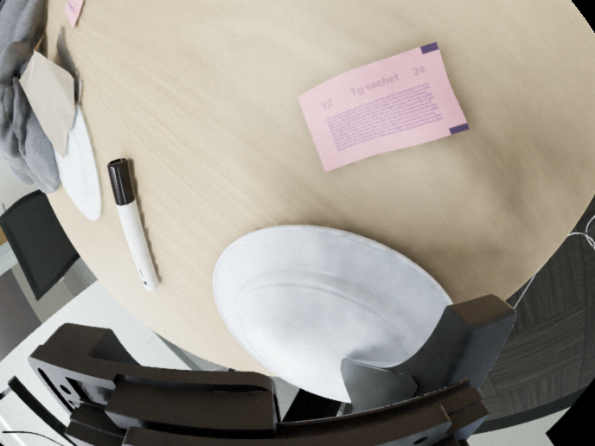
What's the straight distance from the white black marker at (137, 251) over to the white plate at (81, 171)?
roughly 12.0 centimetres
How far do you reckon the brown napkin at (55, 107) is from point (198, 167)?
roughly 22.7 centimetres
Would the white plate at (81, 171) be more than 10 centimetres from the camera in this shot? (yes/no)
yes
For this image, determine the depth of the pink sweetener packet at (384, 90).
roughly 7.9 centimetres
